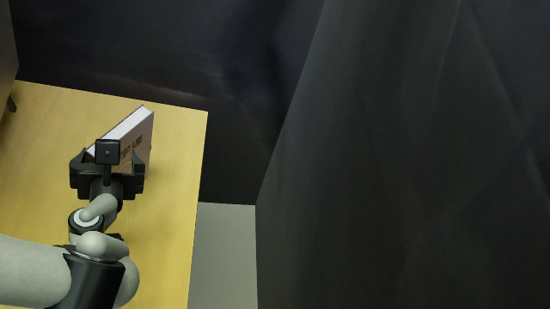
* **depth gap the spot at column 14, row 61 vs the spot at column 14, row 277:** 67.8 cm
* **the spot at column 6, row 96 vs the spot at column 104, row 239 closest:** the spot at column 104, row 239
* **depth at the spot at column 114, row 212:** 99.1 cm
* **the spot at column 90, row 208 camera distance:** 93.1 cm
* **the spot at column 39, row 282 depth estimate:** 57.6 cm
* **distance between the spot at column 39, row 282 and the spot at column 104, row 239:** 8.7 cm
